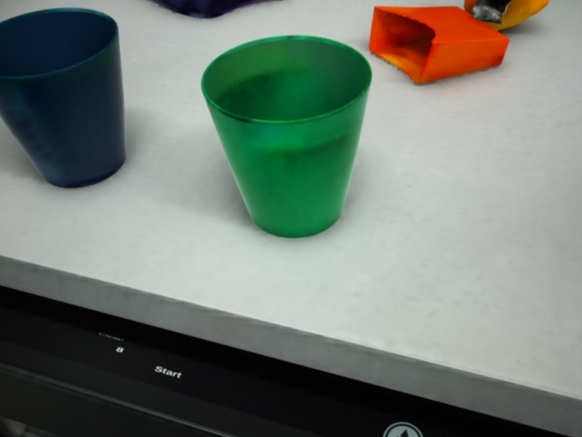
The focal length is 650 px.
Query: Straight-line distance, the blue cup at (55, 69) to the spot at (500, 163) in inches? Round it.
Result: 11 inches
Query: distance from camera to the blue cup at (55, 69) in inches? Round it.
Result: 15 inches
Query: Is the spot at (439, 140) located more distant from the camera compared to the spot at (136, 5)?
Result: No
Query: Taking depth into account, what's the distance between the spot at (136, 5) and the green cup at (256, 87) in inches? Round it.
Result: 11 inches
Query: is the spot at (481, 292) further away than 20 inches from cam
Result: No
Query: Give an estimate of the distance between the spot at (481, 292) and the spot at (439, 140). [inches] Round it.
Result: 5 inches
Query: Let me know the depth of the green cup at (256, 87). [inches] Round it.
Result: 13 inches
Query: Please tell me the depth of the spot at (402, 153) as seen from the camera. [inches] Round it.
Result: 15 inches
